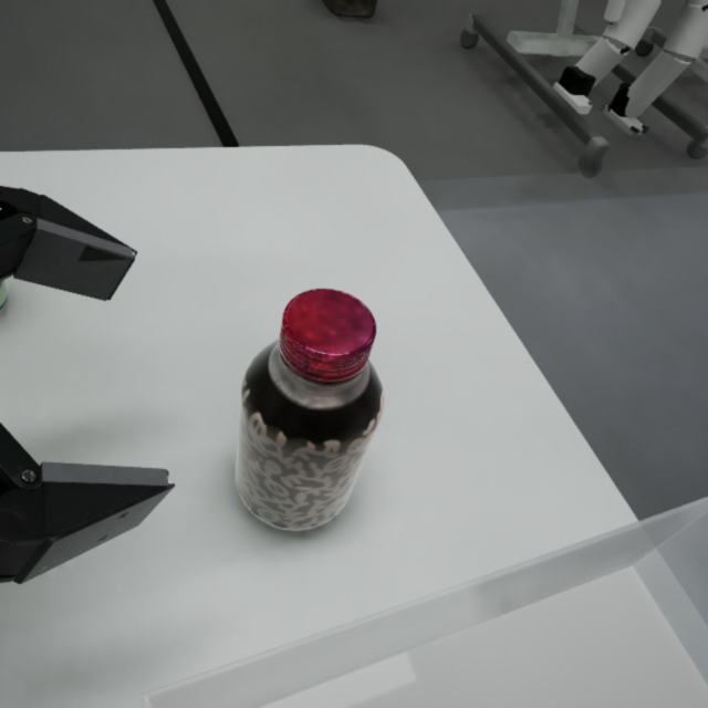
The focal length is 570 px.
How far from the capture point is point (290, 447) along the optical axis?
0.784 ft

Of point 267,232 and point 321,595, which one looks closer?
point 321,595

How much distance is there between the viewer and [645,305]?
1.78m

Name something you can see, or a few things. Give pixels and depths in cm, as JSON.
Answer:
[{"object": "patterned bottle", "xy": [278, 479], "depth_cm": 26.1}]

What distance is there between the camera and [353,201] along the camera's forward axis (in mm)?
509

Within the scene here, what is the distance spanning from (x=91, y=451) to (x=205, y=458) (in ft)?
0.20

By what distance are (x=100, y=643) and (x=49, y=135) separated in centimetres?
190.1

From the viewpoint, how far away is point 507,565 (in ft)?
1.05

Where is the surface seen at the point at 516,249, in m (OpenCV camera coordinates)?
(0.522, -0.336, 1.841)

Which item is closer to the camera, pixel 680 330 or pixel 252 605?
pixel 252 605

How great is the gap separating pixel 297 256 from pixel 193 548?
0.784 feet

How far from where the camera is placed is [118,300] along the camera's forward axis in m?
0.39

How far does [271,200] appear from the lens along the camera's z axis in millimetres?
488

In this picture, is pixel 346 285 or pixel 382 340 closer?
pixel 382 340

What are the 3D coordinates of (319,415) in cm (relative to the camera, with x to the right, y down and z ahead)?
(-1.4, 2.5, 23.4)

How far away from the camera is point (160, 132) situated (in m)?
1.89

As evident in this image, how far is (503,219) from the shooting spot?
76.24 inches

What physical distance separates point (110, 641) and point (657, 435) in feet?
4.86
